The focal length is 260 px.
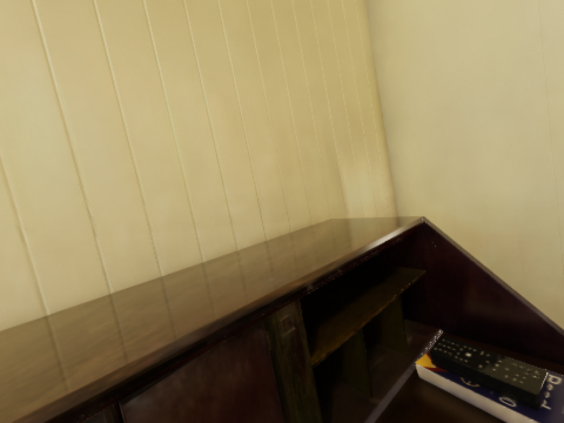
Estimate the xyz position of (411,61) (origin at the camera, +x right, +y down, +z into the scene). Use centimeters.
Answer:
(45.7, -52.5, 90.7)

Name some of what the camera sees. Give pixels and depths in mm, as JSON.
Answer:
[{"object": "remote control", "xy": [481, 369], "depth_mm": 377}]

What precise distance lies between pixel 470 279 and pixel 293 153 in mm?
499

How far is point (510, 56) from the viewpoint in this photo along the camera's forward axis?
70.9cm

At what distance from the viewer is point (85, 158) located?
1.454 ft

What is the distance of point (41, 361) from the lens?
25.1 cm

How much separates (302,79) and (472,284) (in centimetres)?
66.7

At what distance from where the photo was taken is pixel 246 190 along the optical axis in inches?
24.78

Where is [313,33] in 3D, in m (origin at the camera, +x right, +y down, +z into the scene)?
(0.097, -0.546, 0.801)

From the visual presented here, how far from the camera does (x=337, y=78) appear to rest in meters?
0.86

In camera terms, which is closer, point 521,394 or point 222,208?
point 521,394

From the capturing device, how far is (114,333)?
281mm

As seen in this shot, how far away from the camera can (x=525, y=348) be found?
1.489 ft

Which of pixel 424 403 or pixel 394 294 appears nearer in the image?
pixel 424 403

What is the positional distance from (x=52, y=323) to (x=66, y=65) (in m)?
0.40

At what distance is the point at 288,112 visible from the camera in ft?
2.38

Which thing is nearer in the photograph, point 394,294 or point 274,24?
point 394,294

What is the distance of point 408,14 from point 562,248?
0.87 meters
